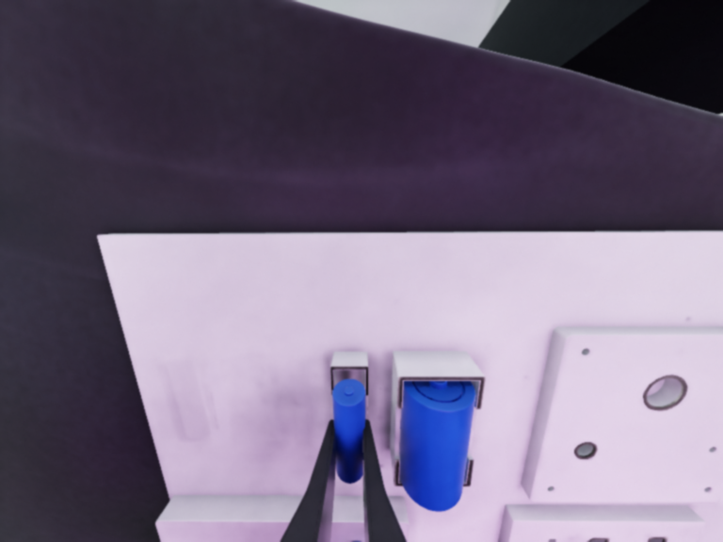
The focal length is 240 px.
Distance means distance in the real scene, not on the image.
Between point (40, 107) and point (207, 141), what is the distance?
0.243 ft

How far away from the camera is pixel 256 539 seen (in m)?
0.142

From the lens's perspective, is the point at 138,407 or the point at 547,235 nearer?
the point at 547,235

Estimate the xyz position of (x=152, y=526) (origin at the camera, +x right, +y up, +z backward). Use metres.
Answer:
(-0.151, -0.185, -0.170)

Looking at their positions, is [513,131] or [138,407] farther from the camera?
[138,407]

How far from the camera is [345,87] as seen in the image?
104mm

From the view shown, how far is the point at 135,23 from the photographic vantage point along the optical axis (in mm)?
98

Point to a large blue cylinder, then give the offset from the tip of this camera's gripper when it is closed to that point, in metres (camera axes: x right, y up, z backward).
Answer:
[424,407], offset (0.031, 0.017, 0.013)

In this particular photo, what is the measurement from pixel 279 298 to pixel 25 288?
139mm

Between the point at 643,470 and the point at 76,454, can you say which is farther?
the point at 76,454

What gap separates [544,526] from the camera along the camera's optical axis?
144mm

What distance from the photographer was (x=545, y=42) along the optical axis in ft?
0.636

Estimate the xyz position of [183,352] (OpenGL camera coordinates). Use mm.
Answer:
(-96, -44, -126)

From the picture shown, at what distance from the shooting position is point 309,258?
0.113 m

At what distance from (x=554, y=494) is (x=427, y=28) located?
0.773 m

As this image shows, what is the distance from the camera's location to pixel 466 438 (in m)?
0.103

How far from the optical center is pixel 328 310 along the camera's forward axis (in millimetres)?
120

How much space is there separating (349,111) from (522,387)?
16.8 centimetres

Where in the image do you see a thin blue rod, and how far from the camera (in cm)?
(346, 394), 9.9 cm
